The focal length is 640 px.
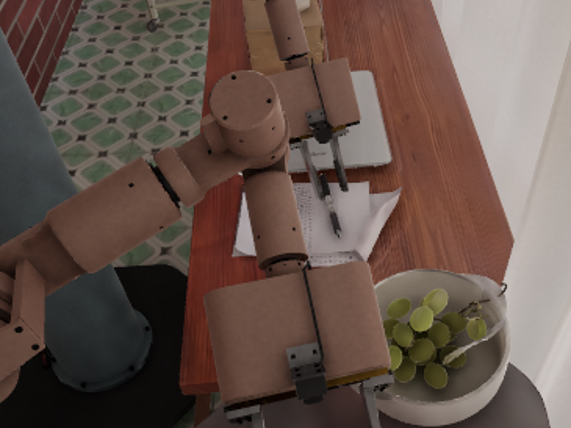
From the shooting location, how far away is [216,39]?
138.9 cm

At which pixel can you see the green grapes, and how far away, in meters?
[413, 345], 0.638 meters

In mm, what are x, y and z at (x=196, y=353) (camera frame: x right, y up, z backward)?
(-119, -190, -881)

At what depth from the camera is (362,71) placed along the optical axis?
4.094ft

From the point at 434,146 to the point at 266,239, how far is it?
0.62m

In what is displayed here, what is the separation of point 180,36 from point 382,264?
1.63 metres

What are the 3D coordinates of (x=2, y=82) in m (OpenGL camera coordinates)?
(-0.368, 0.172, -0.894)

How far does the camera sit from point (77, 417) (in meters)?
1.33

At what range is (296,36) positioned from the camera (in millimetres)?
947

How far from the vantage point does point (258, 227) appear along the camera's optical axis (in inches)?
23.31

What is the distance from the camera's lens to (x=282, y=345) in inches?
21.27

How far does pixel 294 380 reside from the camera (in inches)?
19.49

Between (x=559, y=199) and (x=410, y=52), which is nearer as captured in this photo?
(x=559, y=199)

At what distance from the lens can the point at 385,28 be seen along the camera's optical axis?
4.555 ft

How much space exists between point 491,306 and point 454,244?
0.31 metres

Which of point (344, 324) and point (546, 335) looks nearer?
point (344, 324)

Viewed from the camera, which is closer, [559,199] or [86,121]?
[559,199]

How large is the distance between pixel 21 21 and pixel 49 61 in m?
0.20
